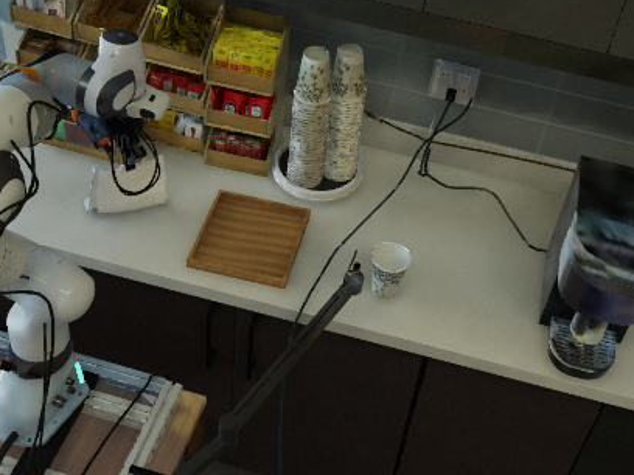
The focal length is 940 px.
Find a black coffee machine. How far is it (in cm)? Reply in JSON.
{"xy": [619, 236], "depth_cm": 190.9}
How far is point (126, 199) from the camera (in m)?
2.146
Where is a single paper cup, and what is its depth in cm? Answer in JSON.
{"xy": [389, 281], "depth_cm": 207.7}
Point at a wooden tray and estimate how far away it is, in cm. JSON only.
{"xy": [260, 232], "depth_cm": 222.6}
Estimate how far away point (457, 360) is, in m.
2.062
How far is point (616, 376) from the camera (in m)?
2.051
